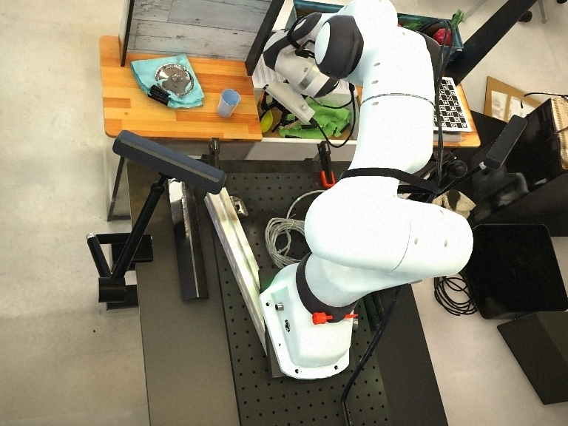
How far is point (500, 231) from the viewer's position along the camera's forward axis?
2197 mm

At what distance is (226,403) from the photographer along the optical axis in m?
1.042

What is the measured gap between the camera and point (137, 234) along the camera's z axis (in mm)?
895

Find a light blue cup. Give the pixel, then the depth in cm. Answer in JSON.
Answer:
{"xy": [225, 108], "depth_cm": 143.3}

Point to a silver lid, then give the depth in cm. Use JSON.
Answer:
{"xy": [172, 83], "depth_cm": 144.4}

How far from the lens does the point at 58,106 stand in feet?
6.423

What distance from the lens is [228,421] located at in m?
1.030

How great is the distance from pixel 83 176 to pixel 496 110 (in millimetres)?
1893

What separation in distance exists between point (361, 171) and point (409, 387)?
23.31 inches

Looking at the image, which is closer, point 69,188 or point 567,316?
point 69,188

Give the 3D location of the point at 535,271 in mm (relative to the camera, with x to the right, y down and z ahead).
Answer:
(959, 222, 2177)

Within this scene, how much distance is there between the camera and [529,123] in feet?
7.193

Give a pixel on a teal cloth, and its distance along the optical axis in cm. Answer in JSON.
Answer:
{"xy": [171, 100], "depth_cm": 142.4}

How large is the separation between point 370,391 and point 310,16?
0.758 meters

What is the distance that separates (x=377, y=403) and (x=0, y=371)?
3.516ft

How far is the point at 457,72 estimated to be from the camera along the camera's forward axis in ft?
5.860

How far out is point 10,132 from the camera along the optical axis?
1.862 m

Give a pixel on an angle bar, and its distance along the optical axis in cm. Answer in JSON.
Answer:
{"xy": [188, 222], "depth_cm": 113.2}

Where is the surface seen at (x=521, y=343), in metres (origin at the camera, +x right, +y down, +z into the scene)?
(0.888, 0.488, 2.130)

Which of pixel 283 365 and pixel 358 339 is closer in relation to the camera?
pixel 283 365

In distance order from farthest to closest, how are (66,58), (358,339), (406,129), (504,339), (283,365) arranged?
(504,339) → (66,58) → (358,339) → (283,365) → (406,129)
